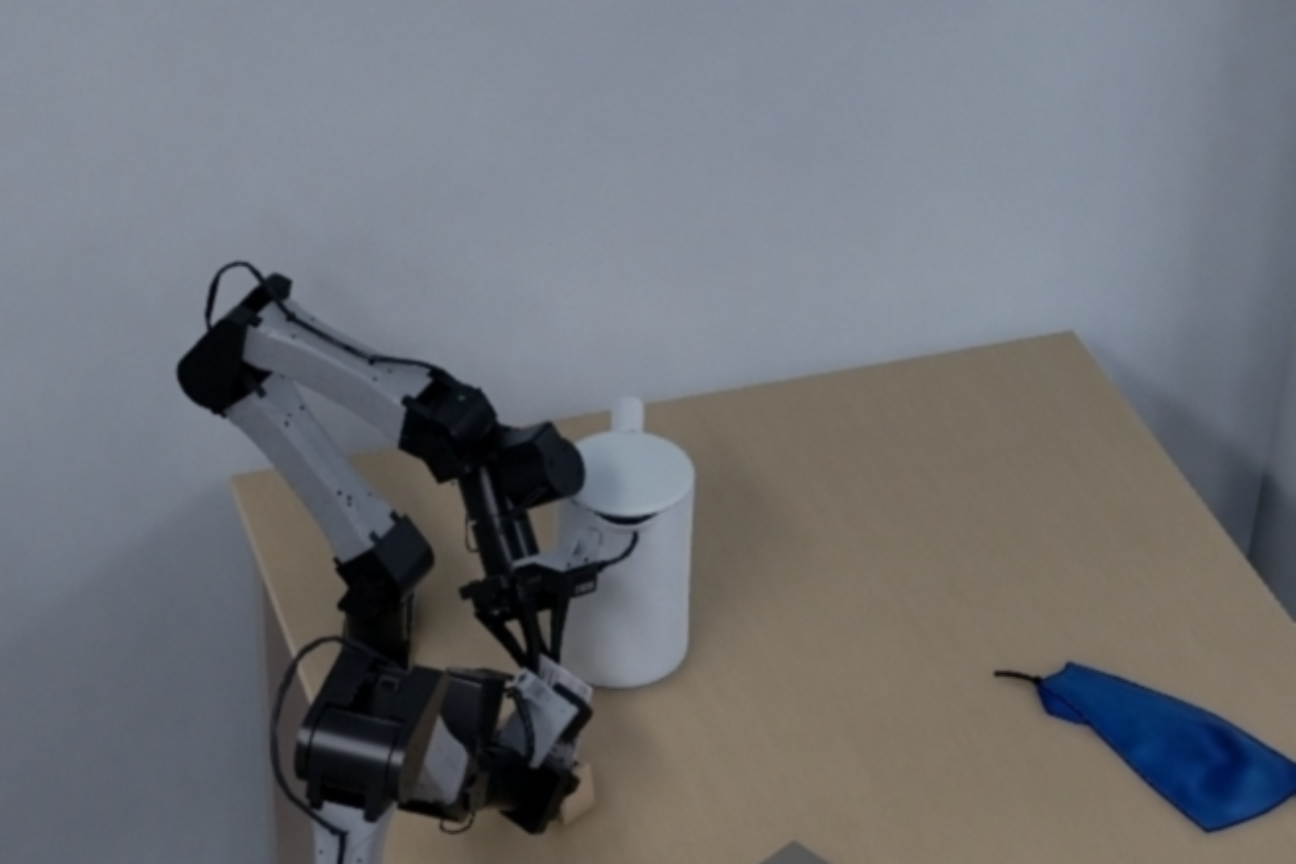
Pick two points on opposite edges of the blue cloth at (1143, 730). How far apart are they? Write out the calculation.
Real size: about 26.5 cm
Edge pixels: (1052, 674), (1272, 810)
Size in pixels = sqrt((1272 - 1052)^2 + (810 - 674)^2) = 259 px
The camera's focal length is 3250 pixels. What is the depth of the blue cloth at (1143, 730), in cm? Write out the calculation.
Distance from the camera = focal length * real size / size in pixels = 3250 * 26.5 / 259 = 332.5 cm
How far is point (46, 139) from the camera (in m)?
3.254
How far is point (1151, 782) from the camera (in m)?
3.181
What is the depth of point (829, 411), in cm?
366.6
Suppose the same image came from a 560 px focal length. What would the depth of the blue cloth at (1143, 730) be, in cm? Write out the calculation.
Distance from the camera = focal length * real size / size in pixels = 560 * 26.5 / 259 = 57.3 cm
